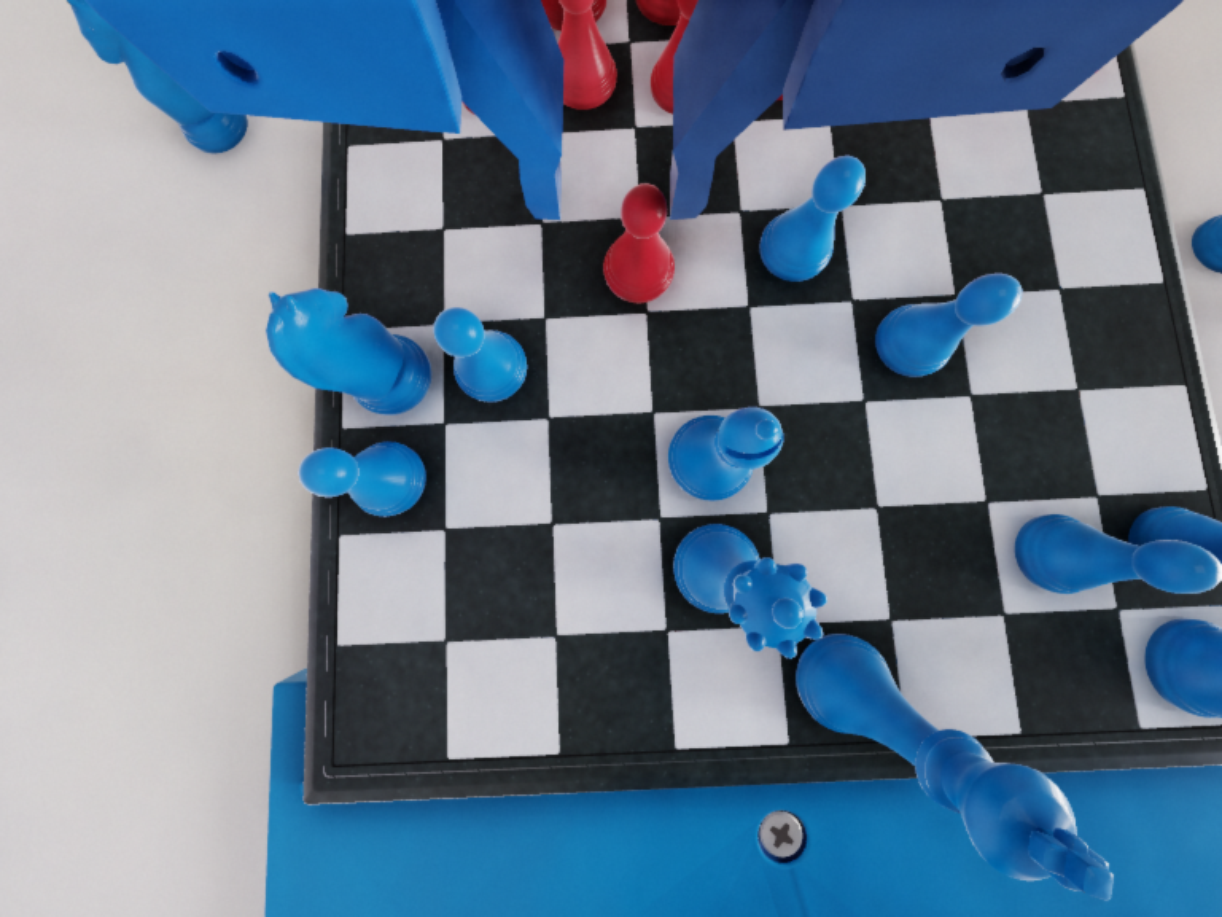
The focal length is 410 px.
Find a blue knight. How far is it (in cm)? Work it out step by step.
Location: (331, 346)
Edge pixels: (270, 312), (427, 391)
Span in the image = √((427 − 270)² + (391 − 312)²) = 176 px
Real span ≈ 3.0 cm
Depth = focal length × real span / span in the image = 410 × 3.0 / 176 = 7.0 cm
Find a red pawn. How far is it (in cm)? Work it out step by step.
Location: (630, 279)
Edge pixels: (638, 184), (638, 302)
Span in the image = 302 − 184 = 118 px
Real span ≈ 2.2 cm
Depth = focal length × real span / span in the image = 410 × 2.2 / 118 = 7.6 cm
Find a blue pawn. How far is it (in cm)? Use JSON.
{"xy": [918, 341], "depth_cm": 7.9}
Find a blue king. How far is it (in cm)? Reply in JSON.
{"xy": [1007, 823], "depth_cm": 4.2}
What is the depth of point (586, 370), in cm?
8.7
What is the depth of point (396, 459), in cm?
7.9
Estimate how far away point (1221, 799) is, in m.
0.08
